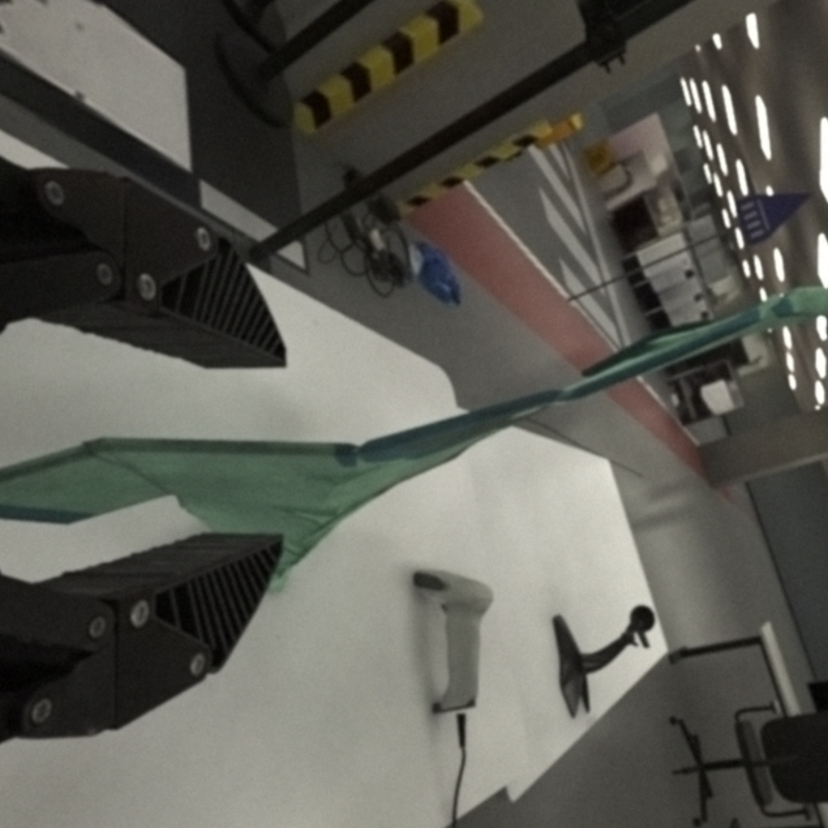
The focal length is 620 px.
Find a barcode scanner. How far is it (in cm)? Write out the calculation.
Position in the image: (471, 601)
Edges: (451, 572), (471, 707)
Apparent size = sqrt((471 - 451)**2 + (707 - 572)**2) = 136 px
True size ~ 14.6 cm
Distance = focal length * true size / apparent size = 620 * 14.6 / 136 = 66.6 cm
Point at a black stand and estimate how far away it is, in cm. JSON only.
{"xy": [579, 666], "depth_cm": 114.1}
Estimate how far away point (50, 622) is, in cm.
9.9
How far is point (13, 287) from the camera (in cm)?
9.3
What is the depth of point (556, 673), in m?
1.116
